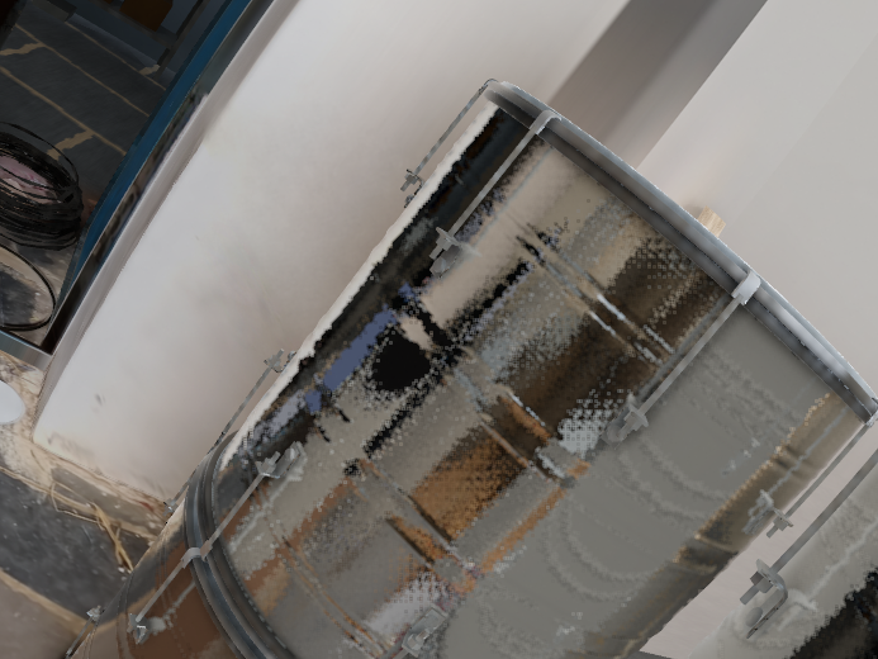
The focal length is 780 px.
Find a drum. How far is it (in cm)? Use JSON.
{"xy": [440, 447], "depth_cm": 50.9}
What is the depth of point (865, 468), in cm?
29.1
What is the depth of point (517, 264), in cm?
49.5
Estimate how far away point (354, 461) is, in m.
0.544
